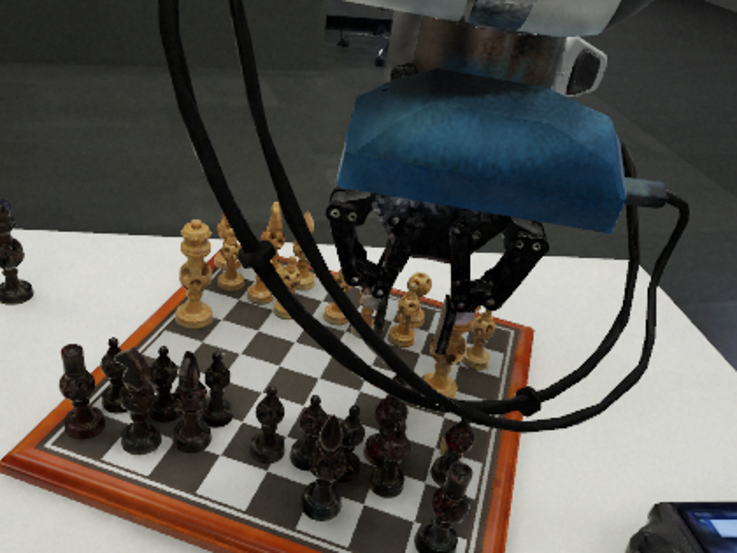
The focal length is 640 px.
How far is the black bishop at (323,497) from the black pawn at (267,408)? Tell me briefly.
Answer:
About 0.076 metres, straight-line.
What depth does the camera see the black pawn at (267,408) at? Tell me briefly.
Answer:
0.460 metres.
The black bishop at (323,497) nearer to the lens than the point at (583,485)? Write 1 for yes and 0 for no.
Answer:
1
